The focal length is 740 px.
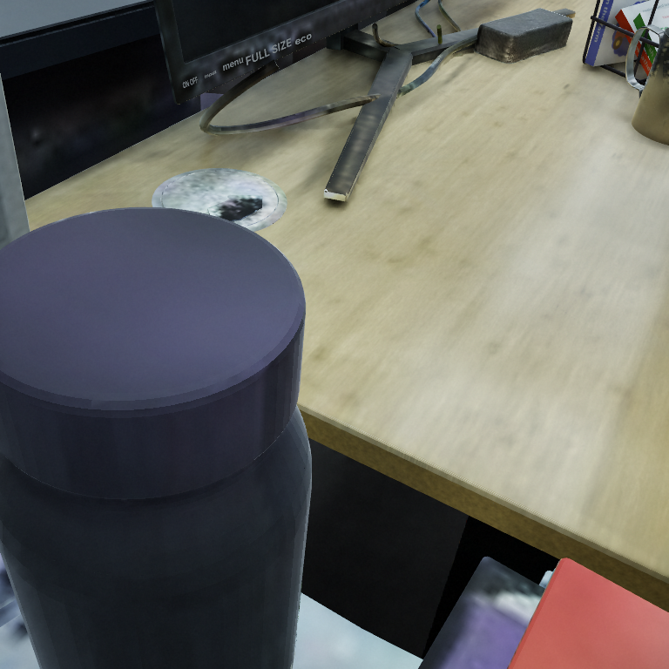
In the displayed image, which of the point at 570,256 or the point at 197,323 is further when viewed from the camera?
the point at 570,256

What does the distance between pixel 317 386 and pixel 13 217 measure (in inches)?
6.69

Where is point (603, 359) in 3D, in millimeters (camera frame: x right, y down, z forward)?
(155, 14, 428)

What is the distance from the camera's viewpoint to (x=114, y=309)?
0.477 ft

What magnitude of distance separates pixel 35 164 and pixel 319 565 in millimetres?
750

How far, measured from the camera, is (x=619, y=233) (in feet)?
1.780

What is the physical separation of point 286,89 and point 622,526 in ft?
1.678

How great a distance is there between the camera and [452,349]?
1.386ft

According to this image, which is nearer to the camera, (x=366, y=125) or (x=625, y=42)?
(x=366, y=125)

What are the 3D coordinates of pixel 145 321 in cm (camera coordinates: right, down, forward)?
(-3.6, -0.2, 14.3)

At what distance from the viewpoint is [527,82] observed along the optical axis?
0.770 metres

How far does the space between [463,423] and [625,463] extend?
0.265ft

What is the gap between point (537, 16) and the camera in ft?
2.803

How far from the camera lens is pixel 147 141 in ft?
1.932

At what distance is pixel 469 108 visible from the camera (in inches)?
27.63

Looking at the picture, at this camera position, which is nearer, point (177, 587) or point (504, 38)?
point (177, 587)

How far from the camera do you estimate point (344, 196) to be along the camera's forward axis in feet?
1.734

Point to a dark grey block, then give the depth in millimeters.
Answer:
(501, 44), 801 millimeters
